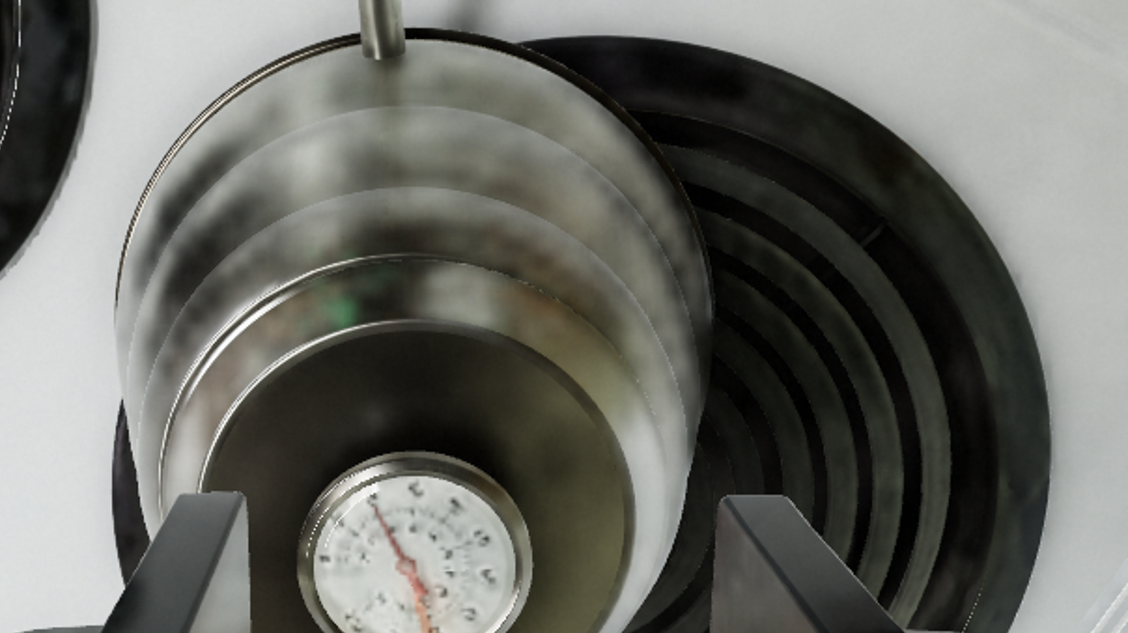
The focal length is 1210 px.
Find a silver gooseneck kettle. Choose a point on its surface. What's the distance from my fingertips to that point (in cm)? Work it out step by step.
Where the fingertips would meet: at (477, 570), depth ≈ 13.4 cm
Silver gooseneck kettle: at (247, 217), depth ≈ 21.8 cm
Ahead = object depth − fingertip depth = 21.8 − 13.4 = 8.4 cm
Right of the fingertips ≈ -3.7 cm
Down from the fingertips ≈ -4.8 cm
Total distance = √(ahead² + right² + down²) = √(8.4² + (-3.7)² + (-4.8)²) = 10.4 cm
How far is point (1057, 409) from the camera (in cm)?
31.6
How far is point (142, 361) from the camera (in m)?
0.23
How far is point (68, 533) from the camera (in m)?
0.33
